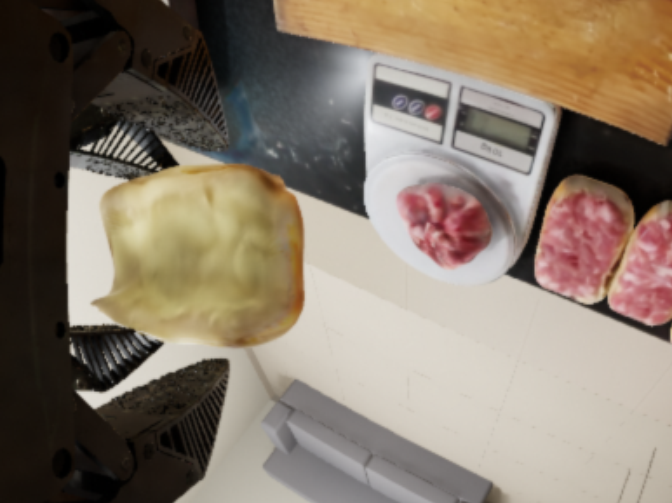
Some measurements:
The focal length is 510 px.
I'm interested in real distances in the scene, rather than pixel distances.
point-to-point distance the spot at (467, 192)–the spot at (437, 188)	26 mm
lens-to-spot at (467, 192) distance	410 mm
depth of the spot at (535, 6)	278 mm
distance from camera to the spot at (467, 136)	384 mm
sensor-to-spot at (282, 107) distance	533 mm
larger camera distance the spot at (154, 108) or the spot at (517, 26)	The spot at (517, 26)
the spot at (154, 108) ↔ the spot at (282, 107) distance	400 mm
